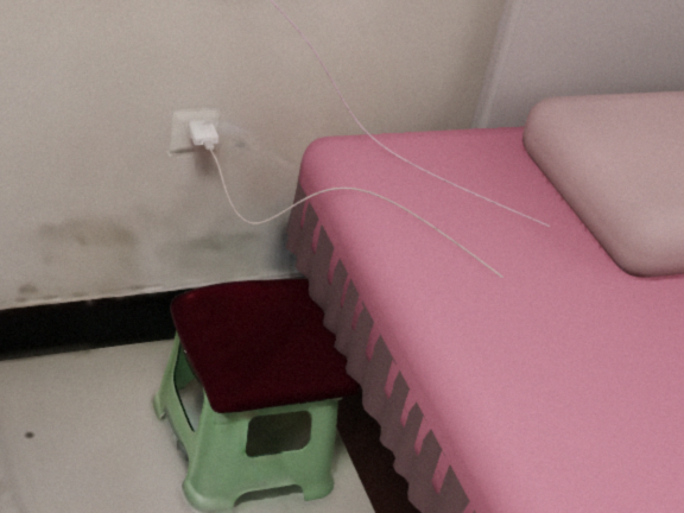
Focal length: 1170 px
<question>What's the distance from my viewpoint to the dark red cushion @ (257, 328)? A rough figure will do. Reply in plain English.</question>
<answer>Depth: 203 cm.</answer>
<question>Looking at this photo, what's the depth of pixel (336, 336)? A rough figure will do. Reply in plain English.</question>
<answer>It's roughly 204 cm from the lens.</answer>
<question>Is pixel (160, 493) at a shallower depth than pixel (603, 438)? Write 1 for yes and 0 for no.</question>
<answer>0</answer>
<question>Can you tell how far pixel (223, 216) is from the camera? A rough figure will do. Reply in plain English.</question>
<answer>224 cm from the camera.</answer>
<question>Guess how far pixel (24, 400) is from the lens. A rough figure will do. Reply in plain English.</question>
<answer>It's 217 cm away.</answer>
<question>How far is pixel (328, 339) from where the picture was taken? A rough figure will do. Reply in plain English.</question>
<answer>Looks like 204 cm.</answer>
